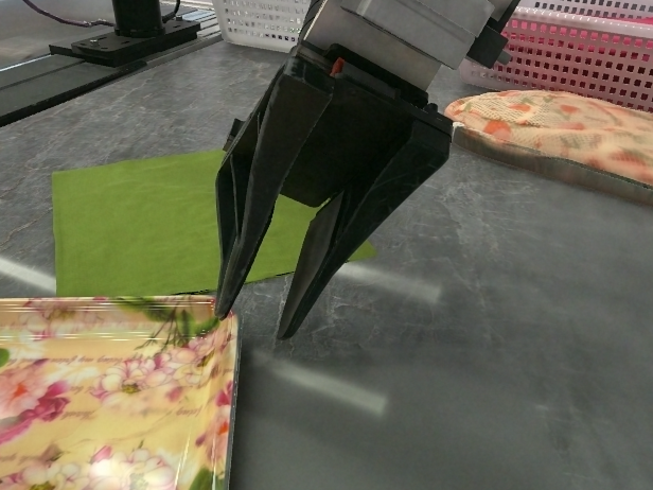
### depth of pixel (x=377, y=243)
A rough figure will do.
approximately 38 centimeters

### For this image, determine the depth of the white basket at pixel (x=468, y=68). A rough figure will do.
approximately 66 centimeters

### Determine whether pixel (x=434, y=353) or pixel (x=442, y=198) is closer to the camera.
pixel (x=434, y=353)

### Estimate the camera's range to pixel (x=629, y=138). A rough figure will do.
approximately 48 centimeters

### Which of pixel (x=362, y=14) and pixel (x=108, y=372) is at the greater distance from the camera?
pixel (x=108, y=372)

### What distance is pixel (x=617, y=129) from the camera at? A rough figure will do.
approximately 49 centimeters

